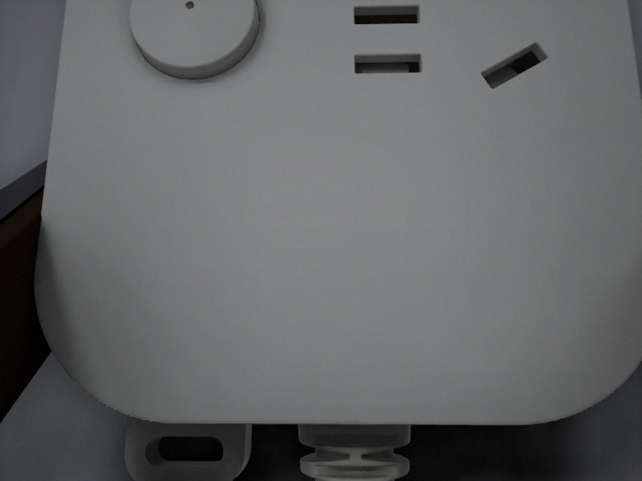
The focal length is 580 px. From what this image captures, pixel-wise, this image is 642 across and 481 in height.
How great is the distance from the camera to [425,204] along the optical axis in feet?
0.206

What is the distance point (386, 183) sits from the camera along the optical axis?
0.208ft

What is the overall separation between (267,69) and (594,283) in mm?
43

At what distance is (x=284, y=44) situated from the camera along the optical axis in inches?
2.67

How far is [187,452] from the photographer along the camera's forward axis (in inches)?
3.48

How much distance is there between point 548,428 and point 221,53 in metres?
0.071

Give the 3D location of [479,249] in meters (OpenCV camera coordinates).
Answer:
(0.017, 0.001, 0.061)

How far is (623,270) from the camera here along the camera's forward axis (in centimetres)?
6.0

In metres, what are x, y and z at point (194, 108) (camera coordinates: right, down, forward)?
(-0.014, -0.015, 0.066)

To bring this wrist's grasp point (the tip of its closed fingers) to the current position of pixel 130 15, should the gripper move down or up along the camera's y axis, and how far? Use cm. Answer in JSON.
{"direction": "up", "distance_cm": 2.1}

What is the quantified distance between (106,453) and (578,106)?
8.1 cm

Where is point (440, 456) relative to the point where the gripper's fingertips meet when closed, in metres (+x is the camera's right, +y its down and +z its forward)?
(0.015, 0.037, 0.004)

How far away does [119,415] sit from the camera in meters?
0.090

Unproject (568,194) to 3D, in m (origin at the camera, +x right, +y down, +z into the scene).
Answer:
(0.027, -0.005, 0.062)

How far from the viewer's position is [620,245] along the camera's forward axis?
6.1cm

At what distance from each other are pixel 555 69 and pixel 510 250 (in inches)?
0.87

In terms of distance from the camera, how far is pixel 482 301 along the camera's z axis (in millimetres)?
60

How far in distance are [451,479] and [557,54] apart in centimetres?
6.1

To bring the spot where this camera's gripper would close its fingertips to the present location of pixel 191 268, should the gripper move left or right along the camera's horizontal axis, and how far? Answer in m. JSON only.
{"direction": "left", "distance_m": 0.017}

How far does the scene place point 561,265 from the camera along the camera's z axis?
61 millimetres

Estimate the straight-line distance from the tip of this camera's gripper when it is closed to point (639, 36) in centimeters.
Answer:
6.3
